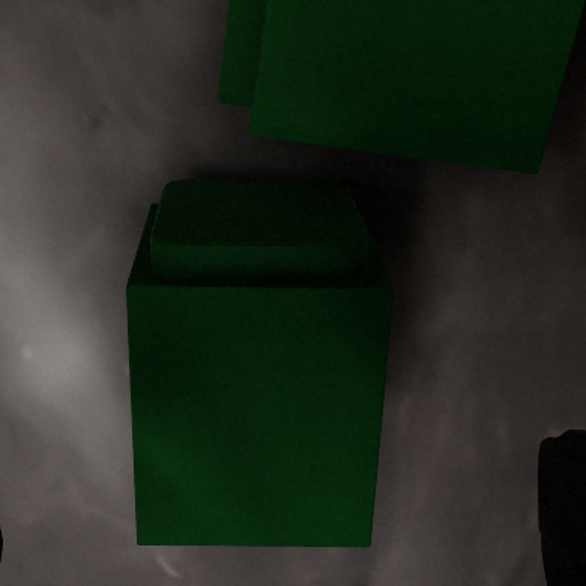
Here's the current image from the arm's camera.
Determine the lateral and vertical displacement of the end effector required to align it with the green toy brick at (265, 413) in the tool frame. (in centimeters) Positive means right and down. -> (0.1, -0.3)
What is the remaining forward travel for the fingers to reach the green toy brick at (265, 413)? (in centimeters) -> 1.2
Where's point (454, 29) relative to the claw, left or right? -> right
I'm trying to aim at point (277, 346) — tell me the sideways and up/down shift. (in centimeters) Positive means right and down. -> (0.2, -1.2)
